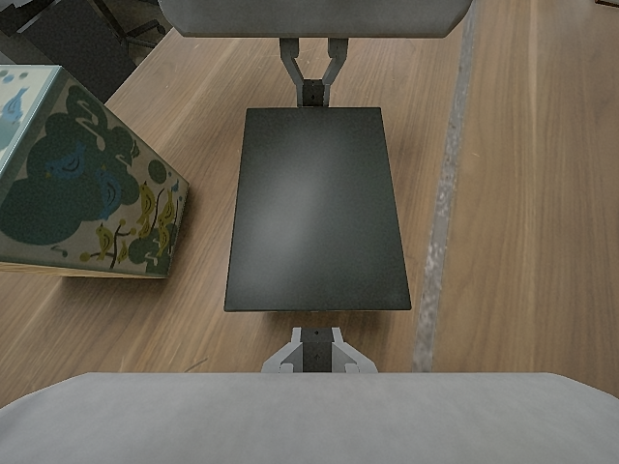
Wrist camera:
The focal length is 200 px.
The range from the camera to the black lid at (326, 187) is 5.6 inches.
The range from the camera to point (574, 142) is 10.0 inches.
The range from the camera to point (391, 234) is 5.2 inches.
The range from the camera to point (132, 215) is 6.3 inches.
